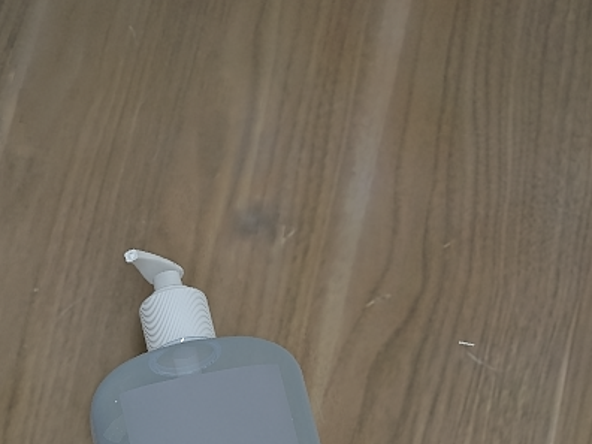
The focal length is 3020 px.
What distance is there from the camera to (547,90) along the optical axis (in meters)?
1.455

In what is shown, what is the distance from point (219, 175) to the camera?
1.429m

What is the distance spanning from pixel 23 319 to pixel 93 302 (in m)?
0.033

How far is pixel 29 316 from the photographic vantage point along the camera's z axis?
1.390m

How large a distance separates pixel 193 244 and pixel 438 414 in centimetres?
14.3

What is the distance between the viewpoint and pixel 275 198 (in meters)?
1.423

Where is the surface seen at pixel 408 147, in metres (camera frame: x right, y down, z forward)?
(0.054, -0.036, 1.438)

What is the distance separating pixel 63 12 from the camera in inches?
58.08

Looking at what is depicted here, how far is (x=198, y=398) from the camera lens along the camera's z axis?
50.66 inches

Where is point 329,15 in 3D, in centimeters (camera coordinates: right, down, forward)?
(1.6, -10.1, 147.6)

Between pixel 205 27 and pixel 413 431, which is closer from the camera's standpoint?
pixel 413 431

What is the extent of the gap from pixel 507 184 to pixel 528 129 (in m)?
0.033

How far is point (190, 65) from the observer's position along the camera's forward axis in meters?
1.461

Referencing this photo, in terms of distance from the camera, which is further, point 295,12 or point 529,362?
point 295,12

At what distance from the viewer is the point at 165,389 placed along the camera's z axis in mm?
1289

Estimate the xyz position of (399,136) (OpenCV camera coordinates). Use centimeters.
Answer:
(5.0, -4.1, 144.1)

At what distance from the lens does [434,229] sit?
1.415 meters

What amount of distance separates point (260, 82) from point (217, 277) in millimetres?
109

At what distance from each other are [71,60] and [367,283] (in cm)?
18.8

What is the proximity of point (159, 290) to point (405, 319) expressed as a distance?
12.1 cm
